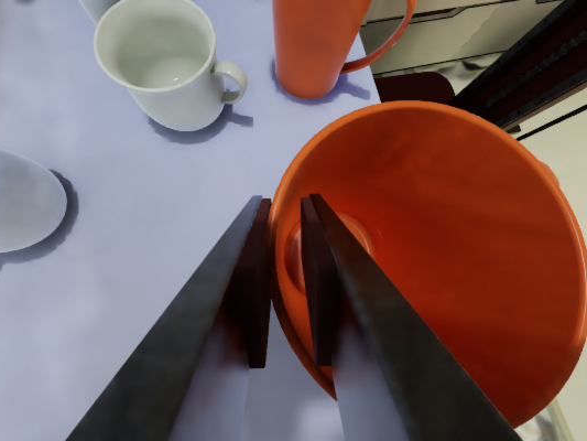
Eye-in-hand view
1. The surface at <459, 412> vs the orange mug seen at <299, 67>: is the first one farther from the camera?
no
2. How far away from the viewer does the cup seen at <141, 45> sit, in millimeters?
175
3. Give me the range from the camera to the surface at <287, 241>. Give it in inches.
5.9
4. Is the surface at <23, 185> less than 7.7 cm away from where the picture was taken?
no
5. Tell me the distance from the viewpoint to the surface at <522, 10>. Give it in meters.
0.953
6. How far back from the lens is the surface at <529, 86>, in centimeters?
45.8
